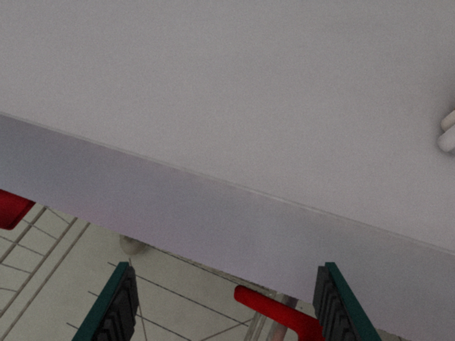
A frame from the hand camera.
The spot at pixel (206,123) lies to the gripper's left.
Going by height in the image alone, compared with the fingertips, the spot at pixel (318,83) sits higher.
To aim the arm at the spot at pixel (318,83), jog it 136mm to the right and 58mm up.
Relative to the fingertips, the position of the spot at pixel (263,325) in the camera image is lower.
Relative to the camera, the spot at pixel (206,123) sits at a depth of 378mm.
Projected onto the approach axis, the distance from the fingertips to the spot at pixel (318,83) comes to 333mm.
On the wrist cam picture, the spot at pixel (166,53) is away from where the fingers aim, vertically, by 99mm up.
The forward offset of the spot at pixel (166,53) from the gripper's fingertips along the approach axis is 383mm.
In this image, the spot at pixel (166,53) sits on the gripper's left.
